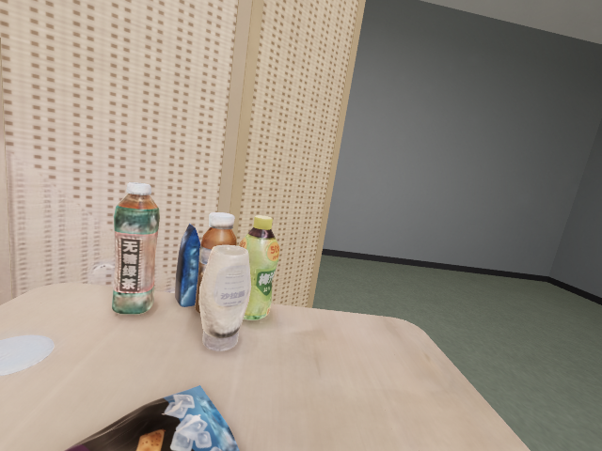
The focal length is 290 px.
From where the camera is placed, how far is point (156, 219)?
1.456ft

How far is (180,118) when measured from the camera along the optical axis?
69.6 centimetres

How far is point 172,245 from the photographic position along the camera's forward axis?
759 millimetres

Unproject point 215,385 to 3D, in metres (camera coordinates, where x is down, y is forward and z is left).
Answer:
(0.190, 0.341, 0.101)

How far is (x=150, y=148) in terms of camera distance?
0.68 metres

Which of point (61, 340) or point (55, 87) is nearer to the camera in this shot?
point (61, 340)

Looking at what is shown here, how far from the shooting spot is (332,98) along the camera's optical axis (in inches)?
39.56

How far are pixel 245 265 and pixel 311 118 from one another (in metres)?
0.71

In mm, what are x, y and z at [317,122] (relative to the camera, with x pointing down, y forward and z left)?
(-352, 981, -56)

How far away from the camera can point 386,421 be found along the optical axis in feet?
1.07

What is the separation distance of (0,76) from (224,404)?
0.69 m

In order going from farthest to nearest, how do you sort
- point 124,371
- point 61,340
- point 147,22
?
point 147,22 → point 61,340 → point 124,371

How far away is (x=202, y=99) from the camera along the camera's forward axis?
71.2cm

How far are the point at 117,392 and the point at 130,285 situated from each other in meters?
0.17

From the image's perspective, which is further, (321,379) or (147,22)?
(147,22)

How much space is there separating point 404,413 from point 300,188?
2.484 feet

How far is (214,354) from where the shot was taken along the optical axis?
394 mm
